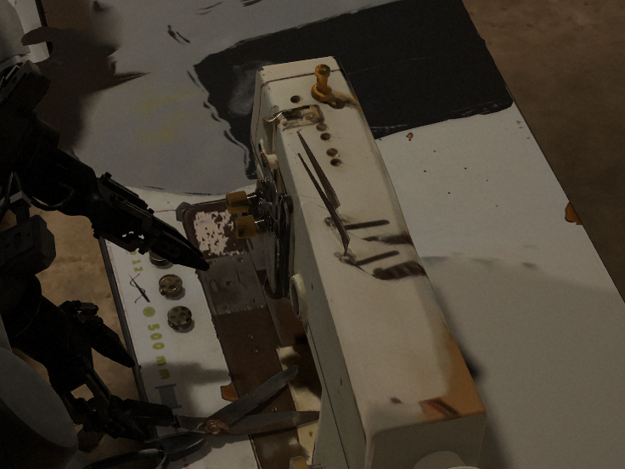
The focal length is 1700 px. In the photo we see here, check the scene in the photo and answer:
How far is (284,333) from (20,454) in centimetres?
71.2

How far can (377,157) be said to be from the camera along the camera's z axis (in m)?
1.55

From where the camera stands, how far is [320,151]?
60.81 inches

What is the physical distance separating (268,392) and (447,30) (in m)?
0.60

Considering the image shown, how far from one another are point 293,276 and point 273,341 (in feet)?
0.58

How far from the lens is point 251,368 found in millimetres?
1674

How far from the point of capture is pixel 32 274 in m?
1.39

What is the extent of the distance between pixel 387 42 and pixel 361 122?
0.46 metres

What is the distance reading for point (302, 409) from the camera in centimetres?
164.1

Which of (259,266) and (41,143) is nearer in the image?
(41,143)

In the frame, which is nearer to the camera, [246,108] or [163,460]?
[163,460]

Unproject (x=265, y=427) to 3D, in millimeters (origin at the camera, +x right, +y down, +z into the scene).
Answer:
(-45, 183, 1618)

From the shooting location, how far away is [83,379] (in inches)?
57.51

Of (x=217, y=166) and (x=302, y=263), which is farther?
(x=217, y=166)

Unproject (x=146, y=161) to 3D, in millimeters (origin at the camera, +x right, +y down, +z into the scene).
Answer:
(-182, -79, 1861)

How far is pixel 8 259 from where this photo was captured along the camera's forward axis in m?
1.38

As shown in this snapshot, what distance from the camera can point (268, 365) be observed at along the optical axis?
1677 mm

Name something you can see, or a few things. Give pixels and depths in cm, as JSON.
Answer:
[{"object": "dark grey scissors", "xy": [227, 424], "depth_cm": 161.2}]
